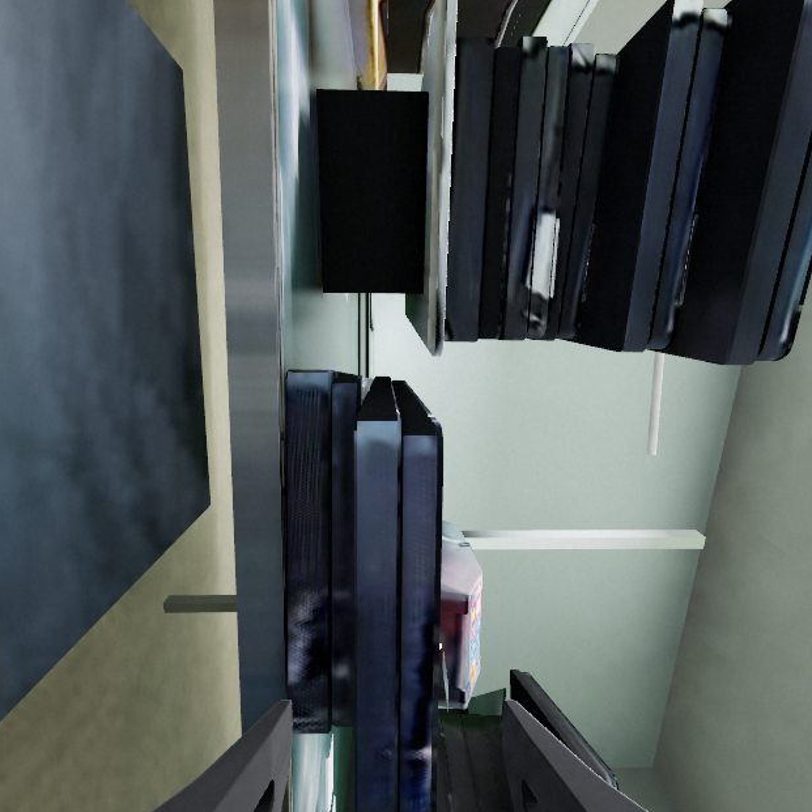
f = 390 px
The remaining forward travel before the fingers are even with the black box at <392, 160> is 14.9 centimetres.
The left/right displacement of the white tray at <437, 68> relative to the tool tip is 2.1 centimetres to the right.
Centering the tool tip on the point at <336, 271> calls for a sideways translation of 3.8 centimetres to the left.
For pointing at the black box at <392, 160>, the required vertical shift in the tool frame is up.
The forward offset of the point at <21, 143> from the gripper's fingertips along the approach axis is 10.4 centimetres.
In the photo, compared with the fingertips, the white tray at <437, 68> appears higher.
